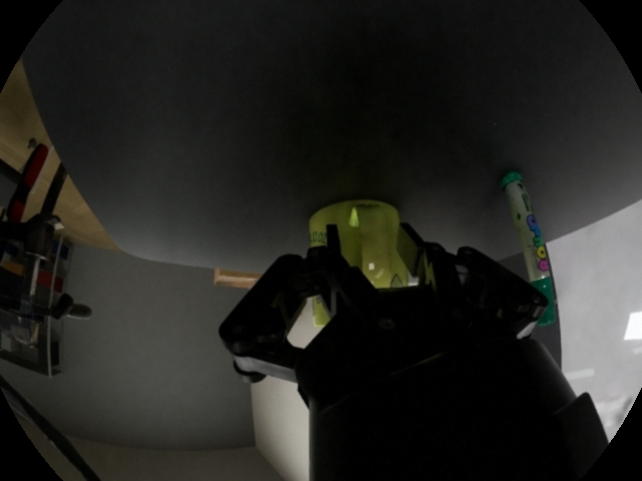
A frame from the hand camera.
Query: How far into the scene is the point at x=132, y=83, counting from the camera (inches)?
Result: About 2.8 inches from the camera.
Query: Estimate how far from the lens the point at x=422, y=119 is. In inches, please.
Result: About 4.3 inches from the camera.
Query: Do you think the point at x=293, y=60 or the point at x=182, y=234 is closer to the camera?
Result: It's the point at x=293, y=60.
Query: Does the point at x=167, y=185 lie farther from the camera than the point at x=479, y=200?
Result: no
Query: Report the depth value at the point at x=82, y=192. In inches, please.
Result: Roughly 5.4 inches from the viewpoint.
